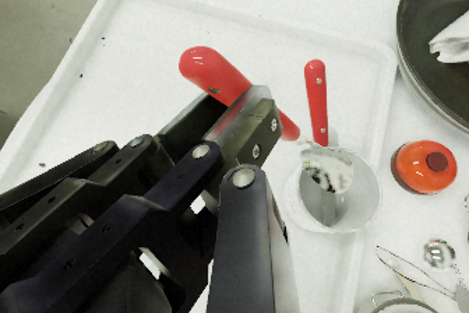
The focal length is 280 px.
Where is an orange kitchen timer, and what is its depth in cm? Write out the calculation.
Position in the image: (434, 173)
Endpoints: (423, 139), (423, 195)
Apparent size = 195 - 139 = 56 px
True size ≈ 6.7 cm
Distance = focal length × true size / apparent size = 280 × 6.7 / 56 = 33.5 cm
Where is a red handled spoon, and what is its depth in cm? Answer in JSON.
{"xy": [215, 70], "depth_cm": 9.4}
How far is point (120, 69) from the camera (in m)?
0.42
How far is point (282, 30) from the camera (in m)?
0.42
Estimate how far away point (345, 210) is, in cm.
34.1
